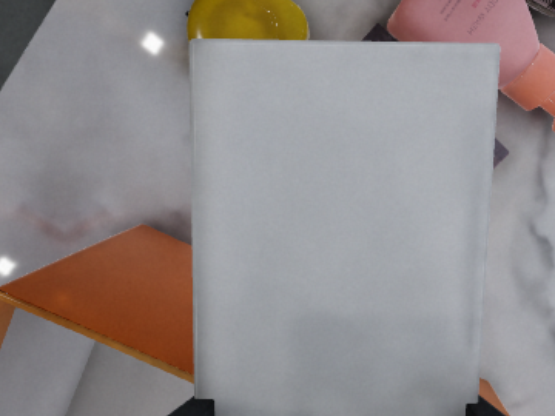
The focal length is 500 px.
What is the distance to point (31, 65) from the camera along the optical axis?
0.26 metres

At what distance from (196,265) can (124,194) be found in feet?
0.60

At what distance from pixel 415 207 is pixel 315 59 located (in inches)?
1.24

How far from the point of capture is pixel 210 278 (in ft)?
0.31

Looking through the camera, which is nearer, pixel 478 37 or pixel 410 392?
pixel 410 392

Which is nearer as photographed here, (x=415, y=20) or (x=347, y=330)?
(x=347, y=330)

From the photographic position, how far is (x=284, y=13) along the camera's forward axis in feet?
0.73

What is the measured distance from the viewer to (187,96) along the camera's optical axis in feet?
0.83

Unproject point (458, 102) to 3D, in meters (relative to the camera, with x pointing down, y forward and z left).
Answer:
(-0.019, 0.085, -0.032)

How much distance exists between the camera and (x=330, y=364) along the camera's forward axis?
9.2 centimetres

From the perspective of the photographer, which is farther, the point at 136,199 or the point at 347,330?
the point at 136,199

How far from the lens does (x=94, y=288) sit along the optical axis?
17.7 cm

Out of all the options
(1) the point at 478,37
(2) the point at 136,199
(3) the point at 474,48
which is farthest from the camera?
(2) the point at 136,199

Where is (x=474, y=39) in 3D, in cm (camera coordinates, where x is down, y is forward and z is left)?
(-6.8, 19.6, -7.9)

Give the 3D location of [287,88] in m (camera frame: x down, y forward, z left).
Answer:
(-0.021, 0.089, -0.002)

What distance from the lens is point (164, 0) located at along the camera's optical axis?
24.8 cm

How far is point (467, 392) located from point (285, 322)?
0.04 meters

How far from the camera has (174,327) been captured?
0.571 feet

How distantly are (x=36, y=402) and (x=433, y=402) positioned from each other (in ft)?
0.66

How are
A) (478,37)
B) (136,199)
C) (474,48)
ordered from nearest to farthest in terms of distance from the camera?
(474,48), (478,37), (136,199)

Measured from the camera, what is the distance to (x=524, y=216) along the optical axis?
9.43 inches

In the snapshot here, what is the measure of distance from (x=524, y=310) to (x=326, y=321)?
0.20 m
